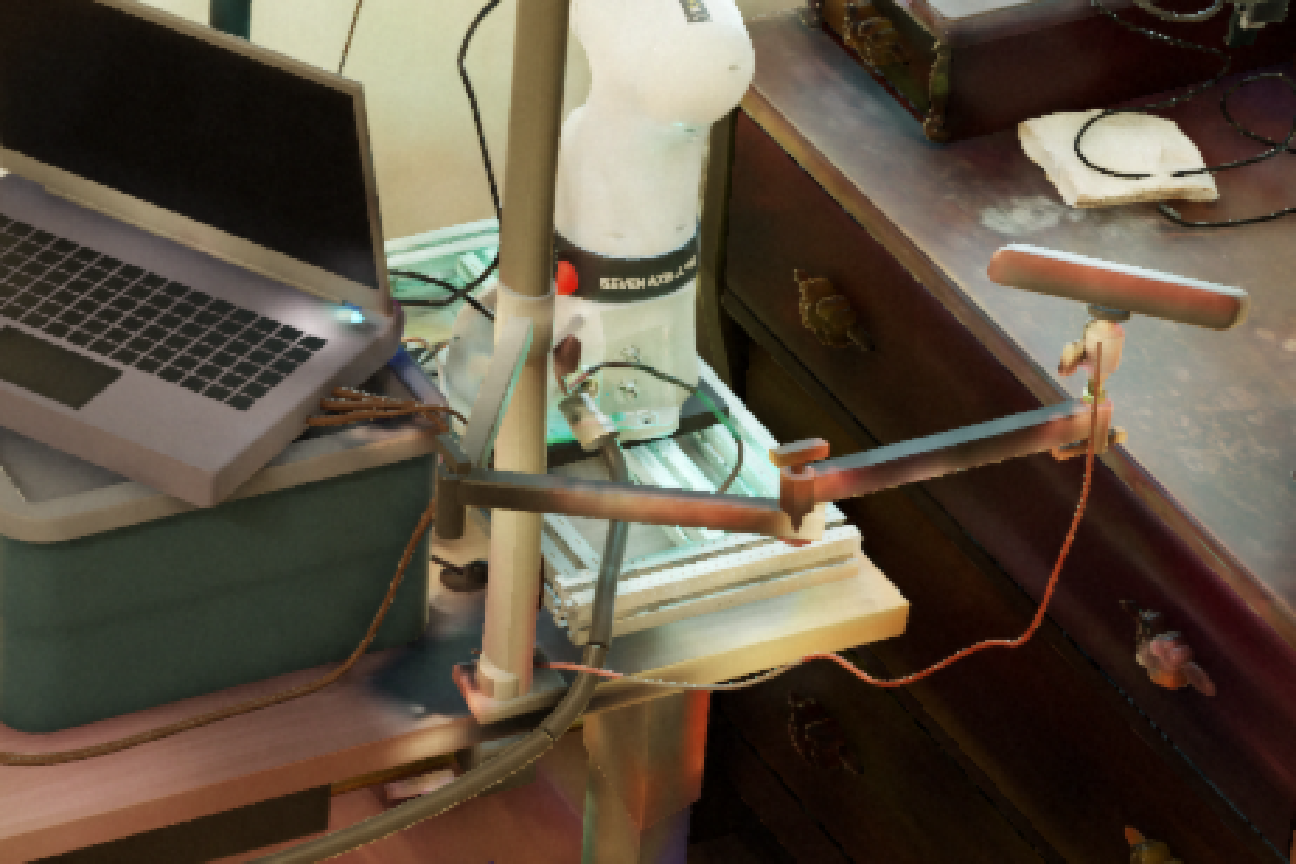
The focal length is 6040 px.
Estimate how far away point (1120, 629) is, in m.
4.781
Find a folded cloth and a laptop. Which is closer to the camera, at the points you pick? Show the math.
Folded cloth: pixel (1053, 147), depth ~ 502.1 cm
Laptop: pixel (144, 307), depth ~ 443.0 cm
Comparison: 443.0 < 502.1
Closer: laptop
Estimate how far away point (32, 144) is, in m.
4.522
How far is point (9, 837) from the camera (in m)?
4.277
